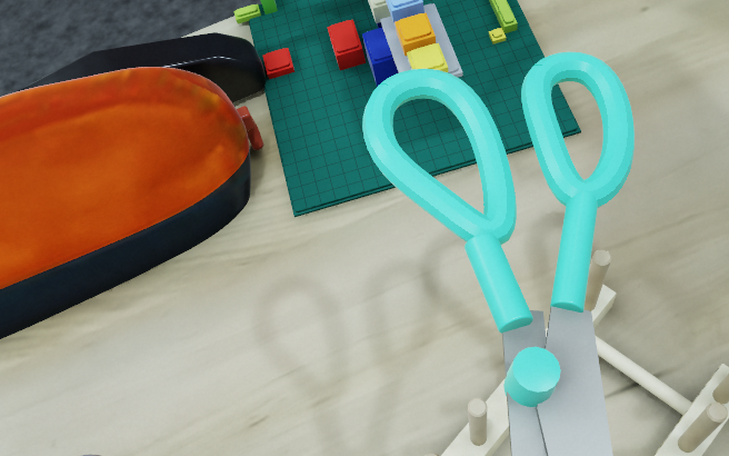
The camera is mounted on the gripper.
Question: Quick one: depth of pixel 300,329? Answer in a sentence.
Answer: The scene depth at pixel 300,329 is 37.9 centimetres.

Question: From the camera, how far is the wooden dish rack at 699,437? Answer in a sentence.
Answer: The estimated depth of the wooden dish rack at 699,437 from the camera is 28.5 centimetres.

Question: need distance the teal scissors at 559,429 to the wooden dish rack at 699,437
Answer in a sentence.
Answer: From the teal scissors at 559,429 to the wooden dish rack at 699,437 it is 12.6 centimetres.

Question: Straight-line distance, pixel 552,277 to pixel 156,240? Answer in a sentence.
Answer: The Euclidean distance from pixel 552,277 to pixel 156,240 measures 20.1 centimetres.

